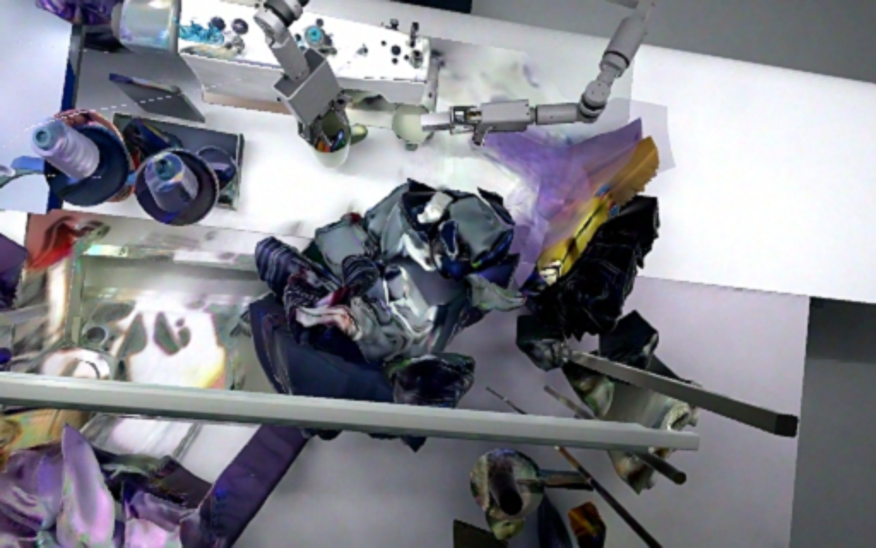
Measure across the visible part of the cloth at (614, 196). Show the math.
Real size ≈ 37.8 cm
Edges: (542, 278), (656, 149)
Size in the image = sqrt((656 - 542)^2 + (278 - 149)^2) = 172 px
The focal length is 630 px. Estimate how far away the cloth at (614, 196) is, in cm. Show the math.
Depth = focal length * real size / size in the image = 630 * 37.8 / 172 = 138.5 cm
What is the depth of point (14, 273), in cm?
132.8
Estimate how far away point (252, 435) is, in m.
1.363
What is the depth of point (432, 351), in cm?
121.3
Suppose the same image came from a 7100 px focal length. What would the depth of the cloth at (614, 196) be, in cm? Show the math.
Depth = focal length * real size / size in the image = 7100 * 37.8 / 172 = 1560.3 cm
